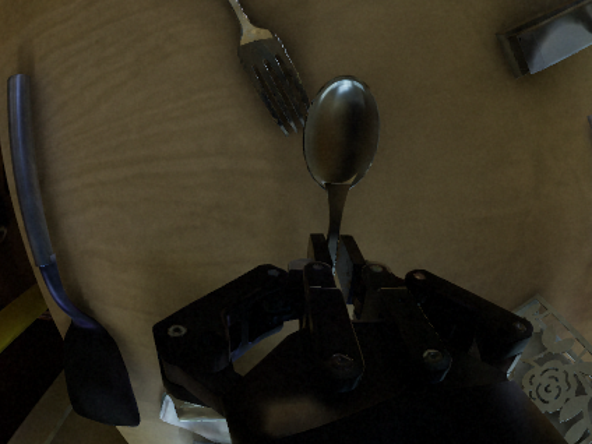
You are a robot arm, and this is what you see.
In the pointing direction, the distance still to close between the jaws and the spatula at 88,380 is 2.2 centimetres.
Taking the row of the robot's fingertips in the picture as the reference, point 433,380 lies below it.
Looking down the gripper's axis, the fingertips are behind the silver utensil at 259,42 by 3.5 centimetres.
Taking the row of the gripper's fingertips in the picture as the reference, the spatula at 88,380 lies below it.
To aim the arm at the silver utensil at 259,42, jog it 4.0 centimetres left and 11.7 centimetres up.
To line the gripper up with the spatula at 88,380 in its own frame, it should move 22.4 centimetres left and 16.9 centimetres down.
